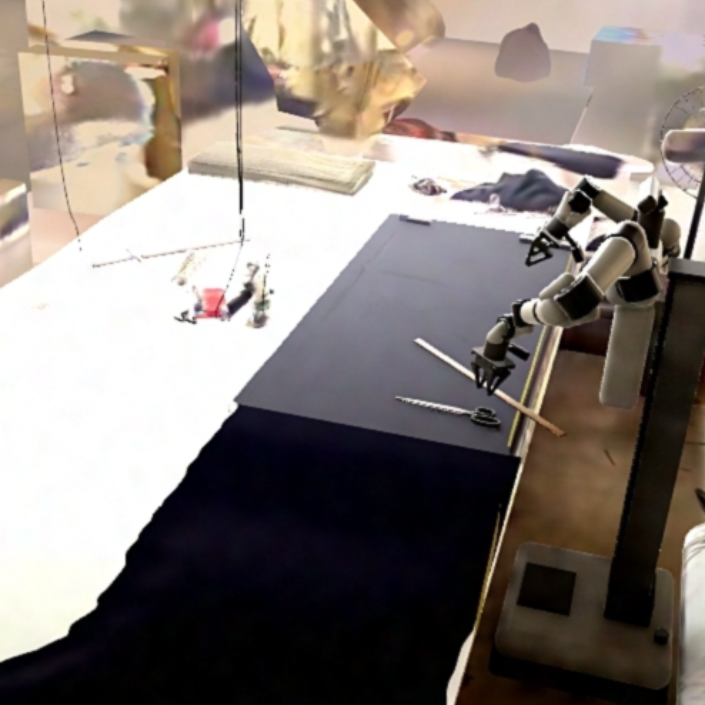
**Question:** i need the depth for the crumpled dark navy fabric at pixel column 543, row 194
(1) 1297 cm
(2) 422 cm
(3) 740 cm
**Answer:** (2) 422 cm

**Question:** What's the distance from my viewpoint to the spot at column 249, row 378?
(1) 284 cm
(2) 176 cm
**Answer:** (1) 284 cm

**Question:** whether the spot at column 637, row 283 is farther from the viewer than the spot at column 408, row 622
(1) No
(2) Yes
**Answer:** (2) Yes

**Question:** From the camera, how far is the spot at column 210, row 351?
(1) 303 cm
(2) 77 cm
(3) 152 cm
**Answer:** (1) 303 cm

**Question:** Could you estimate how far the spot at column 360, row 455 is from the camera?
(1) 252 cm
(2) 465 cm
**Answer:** (1) 252 cm

